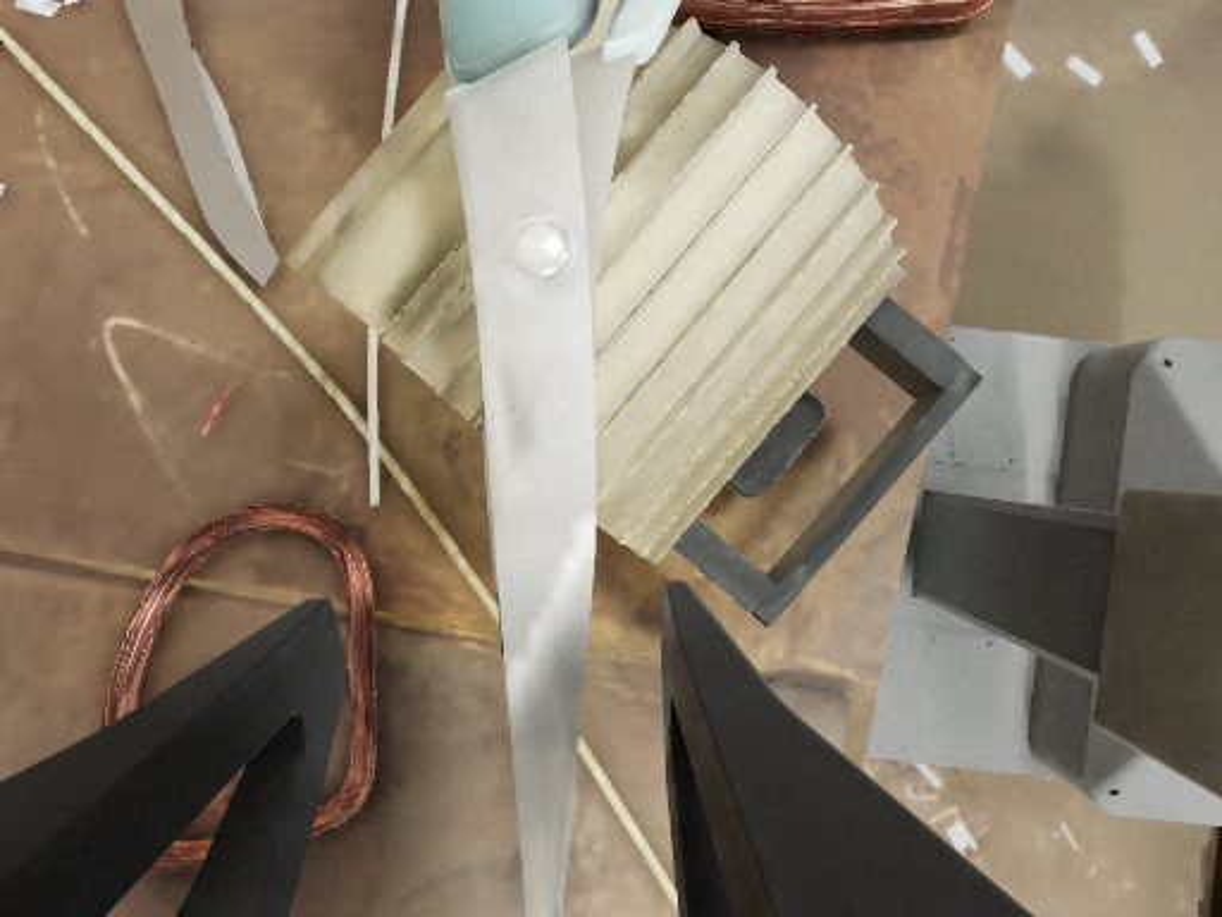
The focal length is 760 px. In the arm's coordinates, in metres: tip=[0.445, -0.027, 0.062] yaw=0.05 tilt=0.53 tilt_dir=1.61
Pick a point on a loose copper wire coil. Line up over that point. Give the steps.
Loose copper wire coil: at (328, 524)
Spot straight below the gripper: (520, 590)
Error right in the picture ≈ -0.093 m
Error up in the picture ≈ -0.006 m (as if seen from straight overhead; perspective puts the point's pixel above the landing spot)
Picture right, in the arm's axes = (cos(yaw), sin(yaw)) = (cos(0.05), sin(0.05)) = (0.999, 0.050)
Picture up, in the arm's axes = (-sin(yaw), cos(yaw)) = (-0.050, 0.999)
Move = error right * picture right + error up * picture up = -0.093 * (0.999, 0.050) + (-0.006) * (-0.050, 0.999) = (-0.093, -0.011) m
Goal = tip + move = (0.445, -0.027) + (-0.093, -0.011) = (0.352, -0.038) m
Length of the move = sqrt((-0.093)^2 + (-0.011)^2) = 0.094 m
Lined up already (within 0.02 m)? 0.094 >= 0.02, so no
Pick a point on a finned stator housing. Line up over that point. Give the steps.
Finned stator housing: at (705, 345)
Spot straight below the gripper: (520, 590)
Error right in the picture ≈ 0.040 m
Error up in the picture ≈ 0.050 m
Picture right, in the arm's axes = (cos(yaw), sin(yaw)) = (cos(0.05), sin(0.05)) = (0.999, 0.050)
Picture up, in the arm's axes = (-sin(yaw), cos(yaw)) = (-0.050, 0.999)
Move = error right * picture right + error up * picture up = 0.040 * (0.999, 0.050) + 0.050 * (-0.050, 0.999) = (0.037, 0.052) m
Goal = tip + move = (0.445, -0.027) + (0.037, 0.052) = (0.482, 0.025) m
Length of the move = sqrt(0.037^2 + 0.052^2) = 0.064 m
Lined up already (within 0.02 m)? 0.064 >= 0.02, so no
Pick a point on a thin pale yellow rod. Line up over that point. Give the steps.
Thin pale yellow rod: at (285, 335)
Spot straight below the gripper: (520, 590)
Error right in the picture ≈ -0.112 m
Error up in the picture ≈ 0.068 m
Picture right, in the arm's axes = (cos(yaw), sin(yaw)) = (cos(0.05), sin(0.05)) = (0.999, 0.050)
Picture up, in the arm's axes = (-sin(yaw), cos(yaw)) = (-0.050, 0.999)
Move = error right * picture right + error up * picture up = -0.112 * (0.999, 0.050) + 0.068 * (-0.050, 0.999) = (-0.115, 0.062) m
Goal = tip + move = (0.445, -0.027) + (-0.115, 0.062) = (0.330, 0.035) m
Length of the move = sqrt((-0.115)^2 + 0.062^2) = 0.131 m
Lined up already (within 0.02 m)? 0.131 >= 0.02, so no
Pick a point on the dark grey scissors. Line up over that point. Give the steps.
Dark grey scissors: at (223, 204)
Spot straight below the gripper: (520, 590)
Error right in the picture ≈ -0.135 m
Error up in the picture ≈ 0.118 m
Picture right, in the arm's axes = (cos(yaw), sin(yaw)) = (cos(0.05), sin(0.05)) = (0.999, 0.050)
Picture up, in the arm's axes = (-sin(yaw), cos(yaw)) = (-0.050, 0.999)
Move = error right * picture right + error up * picture up = -0.135 * (0.999, 0.050) + 0.118 * (-0.050, 0.999) = (-0.141, 0.111) m
Goal = tip + move = (0.445, -0.027) + (-0.141, 0.111) = (0.304, 0.084) m
Length of the move = sqrt((-0.141)^2 + 0.111^2) = 0.179 m
Lined up already (within 0.02 m)? 0.179 >= 0.02, so no
